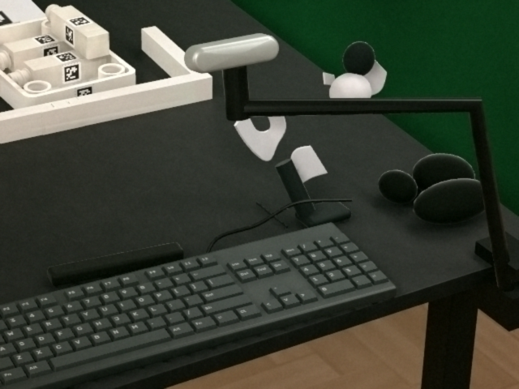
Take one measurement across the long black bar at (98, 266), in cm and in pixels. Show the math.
Physical size ≈ 14.2 cm
Opposite edges: (48, 277), (183, 250)
Size in pixels = sqrt((183 - 48)^2 + (277 - 250)^2) = 138 px
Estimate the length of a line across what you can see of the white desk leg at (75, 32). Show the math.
Physical size ≈ 4.1 cm
Opposite edges: (68, 44), (87, 17)
Size in pixels = sqrt((87 - 68)^2 + (44 - 17)^2) = 33 px
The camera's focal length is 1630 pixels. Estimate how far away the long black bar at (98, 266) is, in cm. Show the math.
Depth = focal length * physical size / size in pixels = 1630 * 14.2 / 138 = 167.7 cm
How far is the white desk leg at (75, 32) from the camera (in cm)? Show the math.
Depth = focal length * physical size / size in pixels = 1630 * 4.1 / 33 = 202.5 cm
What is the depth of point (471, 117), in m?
1.55
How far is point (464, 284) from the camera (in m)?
1.66
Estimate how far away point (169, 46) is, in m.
2.06
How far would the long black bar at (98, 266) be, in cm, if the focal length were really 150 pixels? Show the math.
Depth = focal length * physical size / size in pixels = 150 * 14.2 / 138 = 15.4 cm
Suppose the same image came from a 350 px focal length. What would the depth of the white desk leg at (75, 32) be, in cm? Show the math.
Depth = focal length * physical size / size in pixels = 350 * 4.1 / 33 = 43.5 cm
